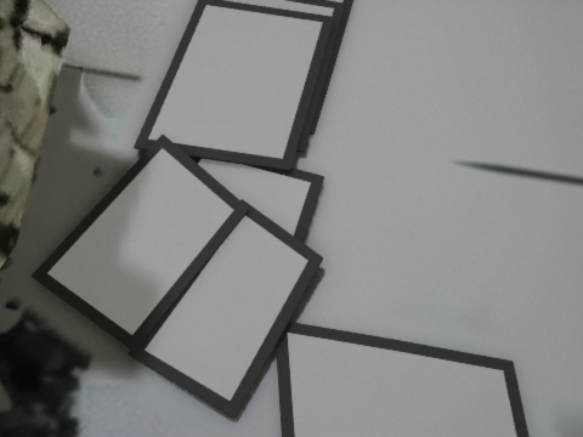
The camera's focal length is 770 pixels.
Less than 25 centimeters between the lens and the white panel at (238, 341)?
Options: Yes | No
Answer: No
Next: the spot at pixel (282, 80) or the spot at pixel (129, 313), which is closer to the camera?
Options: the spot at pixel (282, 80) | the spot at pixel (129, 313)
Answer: the spot at pixel (129, 313)
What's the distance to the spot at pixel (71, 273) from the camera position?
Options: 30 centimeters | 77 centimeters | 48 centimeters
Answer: 48 centimeters
